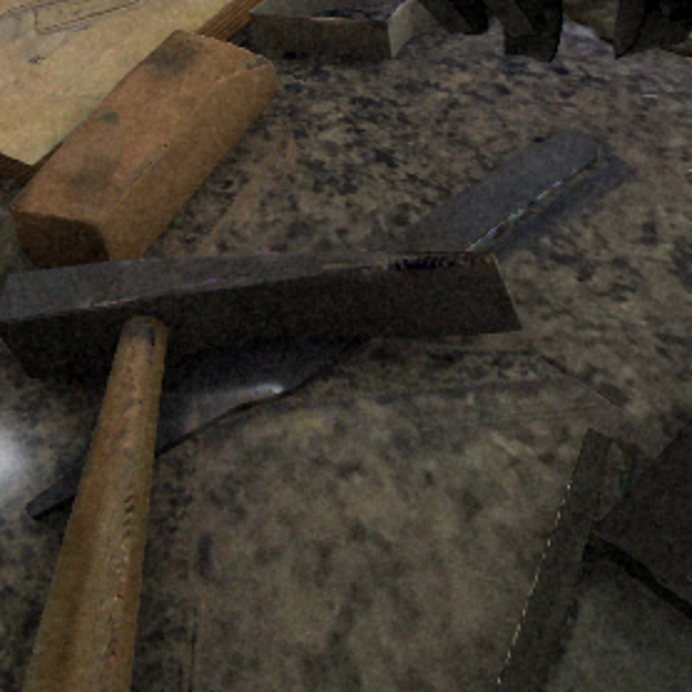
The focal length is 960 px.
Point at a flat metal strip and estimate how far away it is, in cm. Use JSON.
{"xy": [200, 406], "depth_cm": 31.7}
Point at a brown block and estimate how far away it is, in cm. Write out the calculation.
Position in the image: (153, 177)
Opposite edges: (94, 109), (191, 197)
Apparent size = √((191 - 94)² + (197 - 109)²) = 131 px
Physical size ≈ 5.3 cm
Distance = focal length · physical size / apparent size = 960 · 5.3 / 131 = 38.8 cm
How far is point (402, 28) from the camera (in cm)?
44.7
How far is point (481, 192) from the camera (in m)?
0.37
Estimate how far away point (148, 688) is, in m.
0.26
